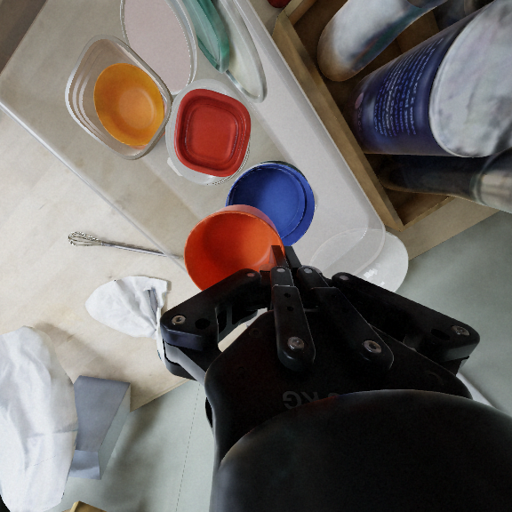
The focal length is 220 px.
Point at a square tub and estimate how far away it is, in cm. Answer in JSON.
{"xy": [104, 49], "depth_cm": 20.9}
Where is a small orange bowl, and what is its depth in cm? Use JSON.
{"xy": [128, 102], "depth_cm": 24.9}
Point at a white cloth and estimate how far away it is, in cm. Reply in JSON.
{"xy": [36, 401], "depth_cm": 37.4}
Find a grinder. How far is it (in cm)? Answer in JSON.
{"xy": [372, 29], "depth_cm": 16.5}
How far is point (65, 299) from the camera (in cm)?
39.2
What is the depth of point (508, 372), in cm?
20.1
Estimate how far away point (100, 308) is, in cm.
39.1
